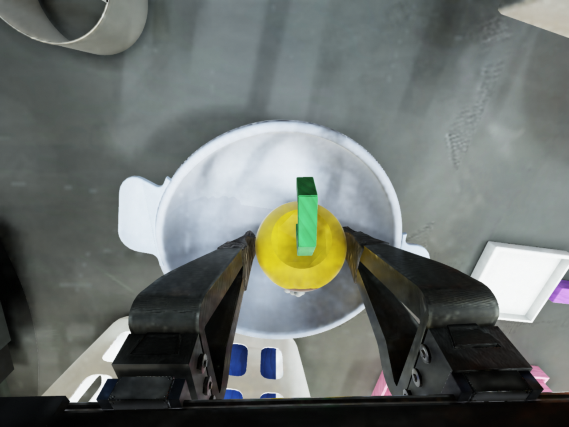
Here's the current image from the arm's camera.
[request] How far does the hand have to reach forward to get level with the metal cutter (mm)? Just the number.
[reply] 27
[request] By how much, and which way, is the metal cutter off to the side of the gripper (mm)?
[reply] 88 left
